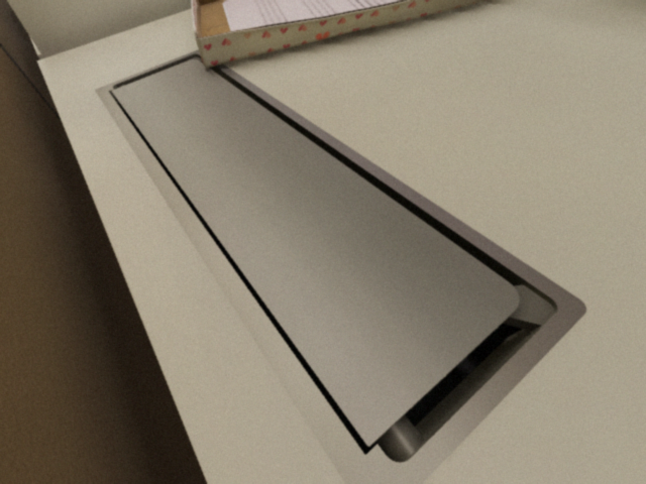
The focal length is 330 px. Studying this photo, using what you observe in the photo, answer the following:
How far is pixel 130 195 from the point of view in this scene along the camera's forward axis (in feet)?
0.870

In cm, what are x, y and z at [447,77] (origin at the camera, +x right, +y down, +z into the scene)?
(12.0, -15.9, 32.0)

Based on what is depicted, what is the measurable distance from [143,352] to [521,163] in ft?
1.056

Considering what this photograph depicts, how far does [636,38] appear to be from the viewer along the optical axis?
32.2cm

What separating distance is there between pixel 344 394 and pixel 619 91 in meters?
0.325

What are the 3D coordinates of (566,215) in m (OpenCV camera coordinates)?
(0.147, -0.016, 0.201)

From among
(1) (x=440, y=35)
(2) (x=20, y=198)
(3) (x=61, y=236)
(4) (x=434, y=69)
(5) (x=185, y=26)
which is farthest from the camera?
(5) (x=185, y=26)

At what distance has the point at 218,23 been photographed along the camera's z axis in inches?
18.72

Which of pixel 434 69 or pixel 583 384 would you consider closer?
pixel 583 384

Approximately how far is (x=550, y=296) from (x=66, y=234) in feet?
1.111

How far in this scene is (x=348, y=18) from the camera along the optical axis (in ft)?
1.265

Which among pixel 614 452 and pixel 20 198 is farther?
pixel 20 198

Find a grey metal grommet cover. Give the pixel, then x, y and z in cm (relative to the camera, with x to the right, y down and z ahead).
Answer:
(301, 216), at (-1.5, -1.7, 22.6)

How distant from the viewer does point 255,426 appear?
14.9 centimetres

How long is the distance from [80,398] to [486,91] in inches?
14.21

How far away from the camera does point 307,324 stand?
0.176m

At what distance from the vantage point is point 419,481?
0.423 feet

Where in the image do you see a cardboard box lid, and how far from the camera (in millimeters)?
(260, 38), 381 millimeters

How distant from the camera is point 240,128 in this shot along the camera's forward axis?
30.6cm
